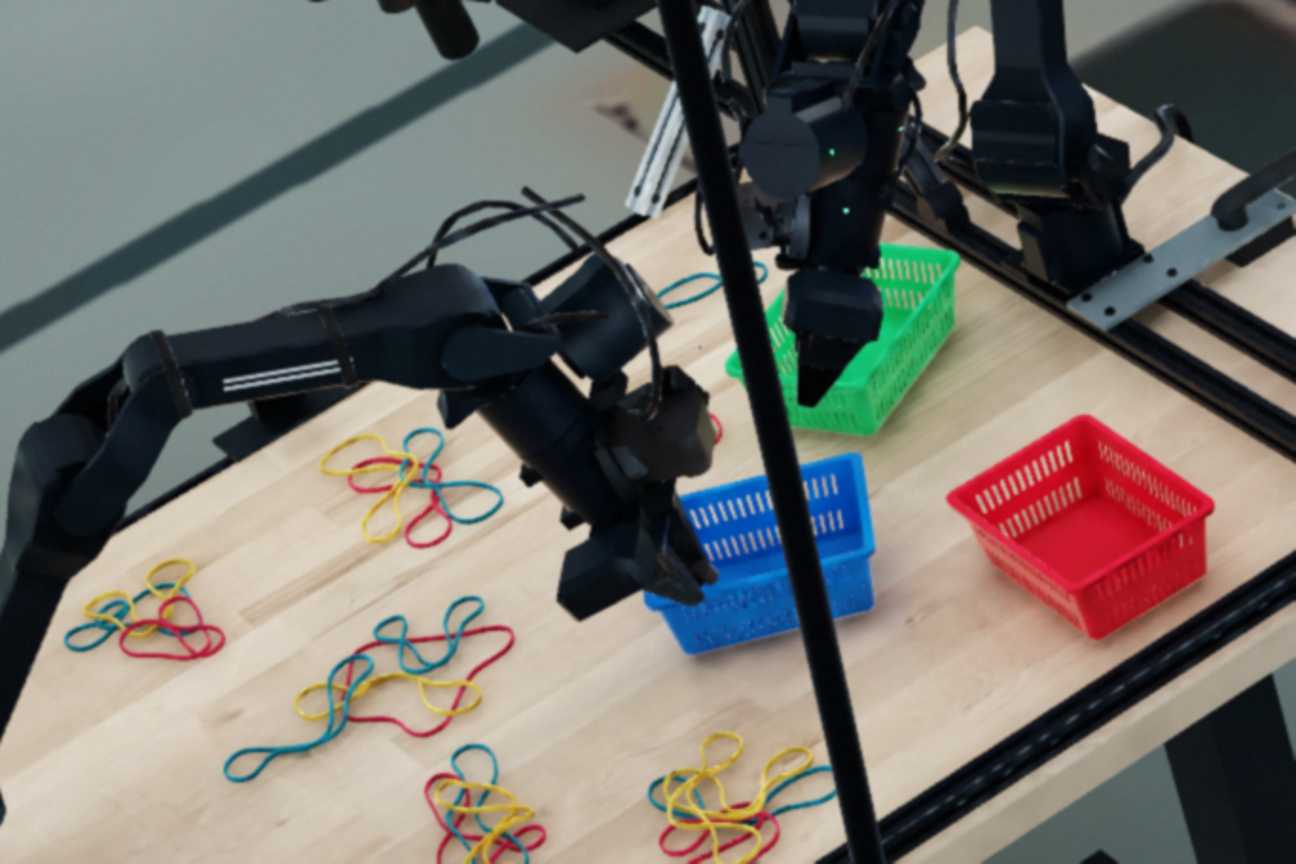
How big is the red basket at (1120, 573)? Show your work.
True span ≈ 11.8 cm
Opposite edges: (1031, 594), (1141, 449)
Apparent span = sqrt((1141 - 1031)^2 + (594 - 449)^2) = 182 px
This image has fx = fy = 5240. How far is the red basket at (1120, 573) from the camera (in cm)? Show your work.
Depth = focal length * true span / apparent span = 5240 * 11.8 / 182 = 339.7 cm
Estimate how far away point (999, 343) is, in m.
3.624
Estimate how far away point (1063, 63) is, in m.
3.540
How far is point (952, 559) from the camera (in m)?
3.442
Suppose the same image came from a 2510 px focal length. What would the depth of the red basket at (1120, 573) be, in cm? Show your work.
Depth = focal length * true span / apparent span = 2510 * 11.8 / 182 = 162.7 cm
